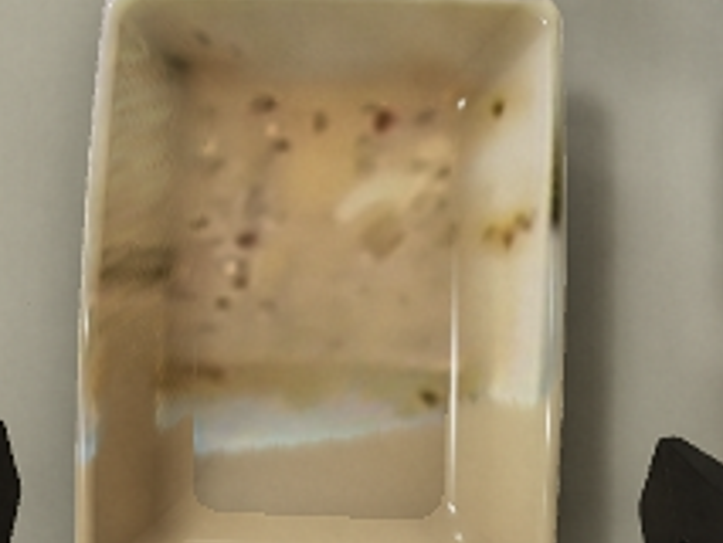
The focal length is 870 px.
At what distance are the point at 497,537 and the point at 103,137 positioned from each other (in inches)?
3.93

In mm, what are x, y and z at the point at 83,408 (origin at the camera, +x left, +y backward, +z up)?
(47, -143, -24)

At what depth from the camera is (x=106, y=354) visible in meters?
0.145

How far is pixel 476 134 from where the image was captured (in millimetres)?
161

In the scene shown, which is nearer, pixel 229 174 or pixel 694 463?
pixel 694 463

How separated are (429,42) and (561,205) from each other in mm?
39

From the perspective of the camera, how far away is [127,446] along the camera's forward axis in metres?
0.150

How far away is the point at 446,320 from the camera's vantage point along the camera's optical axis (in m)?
0.163

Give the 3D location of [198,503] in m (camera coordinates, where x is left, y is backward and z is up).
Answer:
(0.031, -0.160, -0.045)

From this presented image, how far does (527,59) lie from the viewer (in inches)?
5.92

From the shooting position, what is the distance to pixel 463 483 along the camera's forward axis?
159 millimetres

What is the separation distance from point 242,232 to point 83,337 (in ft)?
0.121

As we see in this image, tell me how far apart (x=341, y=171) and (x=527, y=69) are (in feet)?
0.131

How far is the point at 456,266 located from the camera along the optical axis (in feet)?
0.532

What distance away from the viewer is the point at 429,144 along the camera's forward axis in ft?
0.537
